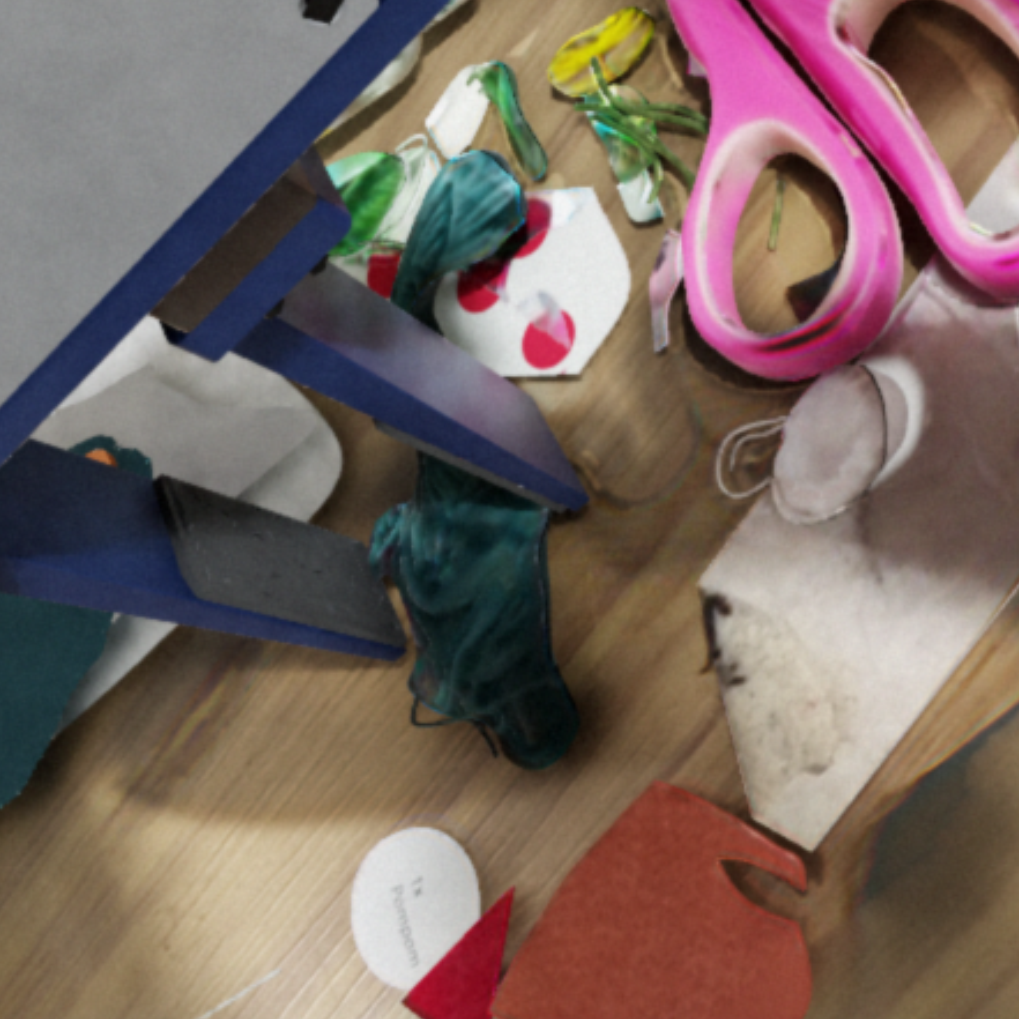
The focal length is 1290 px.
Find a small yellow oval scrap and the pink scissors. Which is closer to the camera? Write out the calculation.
Small yellow oval scrap: pixel (634, 21), depth ~ 25.2 cm
Pink scissors: pixel (742, 137), depth ~ 22.7 cm
Comparison: 22.7 < 25.2
Answer: pink scissors
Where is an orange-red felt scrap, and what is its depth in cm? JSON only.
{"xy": [662, 925], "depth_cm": 21.7}
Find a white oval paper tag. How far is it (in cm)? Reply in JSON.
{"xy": [412, 918], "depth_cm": 24.2}
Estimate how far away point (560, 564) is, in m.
0.24
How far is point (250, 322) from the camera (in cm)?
15.7
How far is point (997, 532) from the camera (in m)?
0.20
